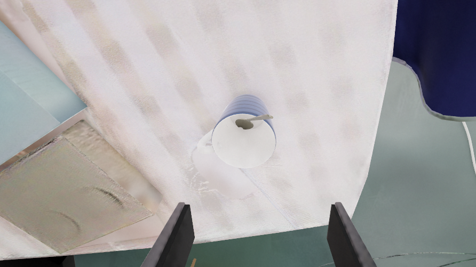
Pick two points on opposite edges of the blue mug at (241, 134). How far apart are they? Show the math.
Real span ≈ 8.0 cm
Endpoints: (219, 117), (270, 157)
Apparent span = sqrt((270 - 219)^2 + (157 - 117)^2) = 65 px
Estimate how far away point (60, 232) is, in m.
0.438
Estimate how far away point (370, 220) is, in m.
1.627
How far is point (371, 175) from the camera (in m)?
1.423
